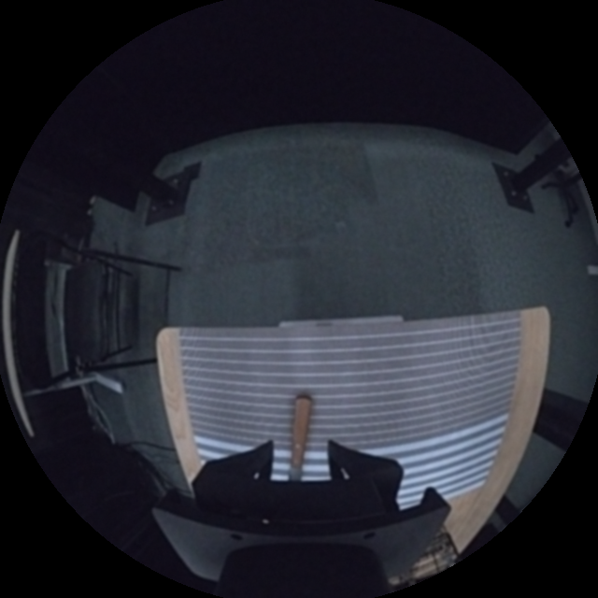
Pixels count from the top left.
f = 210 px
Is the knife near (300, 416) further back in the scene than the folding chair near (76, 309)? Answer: No
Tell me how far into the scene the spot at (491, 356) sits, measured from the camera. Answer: Roughly 180 millimeters from the viewpoint.
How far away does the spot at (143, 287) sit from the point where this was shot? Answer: Around 935 millimeters.
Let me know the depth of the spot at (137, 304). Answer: It's roughly 935 millimeters from the lens.
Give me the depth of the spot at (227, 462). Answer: 71 millimeters, roughly.
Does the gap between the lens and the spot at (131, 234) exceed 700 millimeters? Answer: Yes
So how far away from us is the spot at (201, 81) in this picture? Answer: I'd say 413 millimeters.
